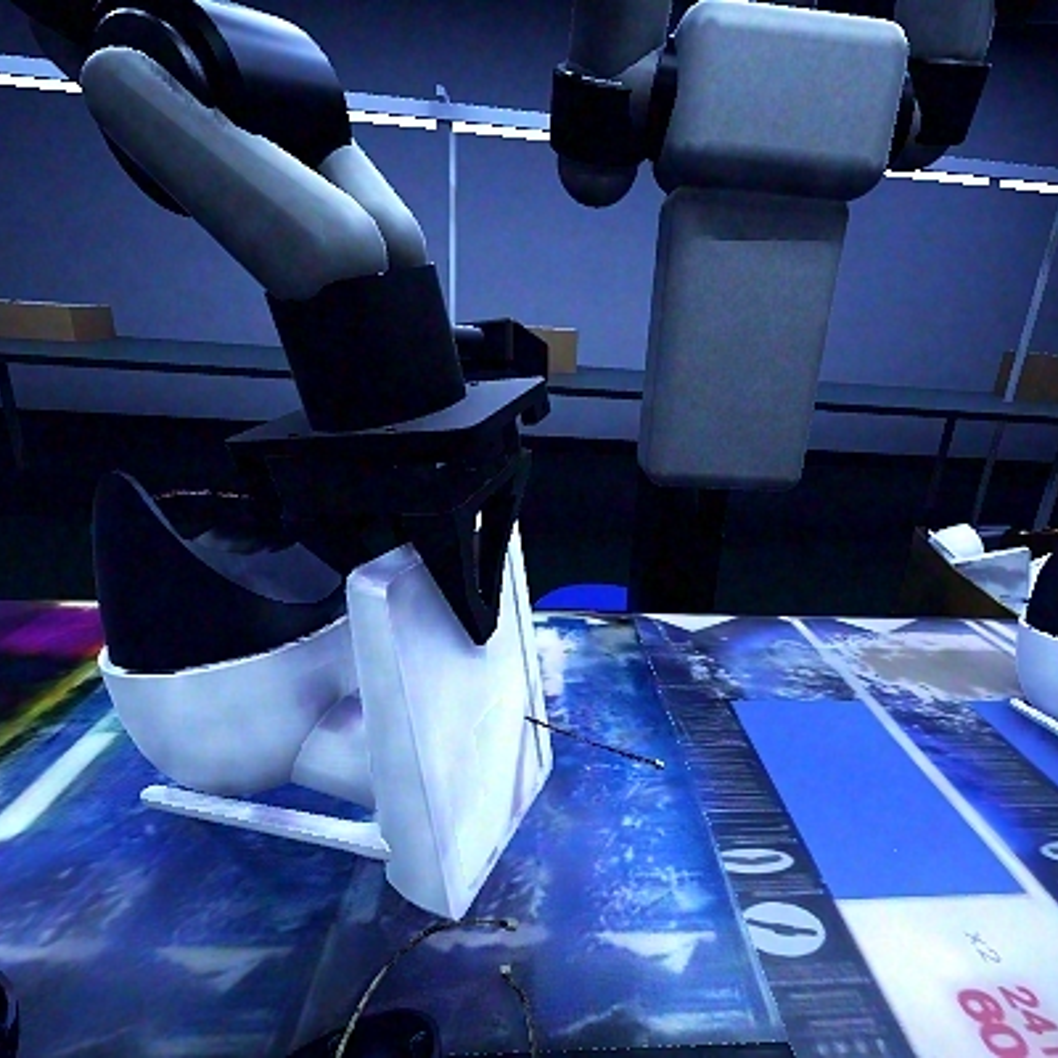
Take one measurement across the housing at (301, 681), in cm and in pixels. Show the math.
True size ~ 19.8 cm
Opposite edges: (106, 638), (549, 736)
Size in pixels = sqrt((549 - 106)**2 + (736 - 638)**2) = 454 px
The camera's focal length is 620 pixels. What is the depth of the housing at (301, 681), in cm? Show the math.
Distance = focal length * true size / size in pixels = 620 * 19.8 / 454 = 27.0 cm
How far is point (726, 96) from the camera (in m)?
0.50
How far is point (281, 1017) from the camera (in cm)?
25.6
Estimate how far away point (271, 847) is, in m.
0.33
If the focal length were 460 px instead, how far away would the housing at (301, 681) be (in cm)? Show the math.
Distance = focal length * true size / size in pixels = 460 * 19.8 / 454 = 20.1 cm
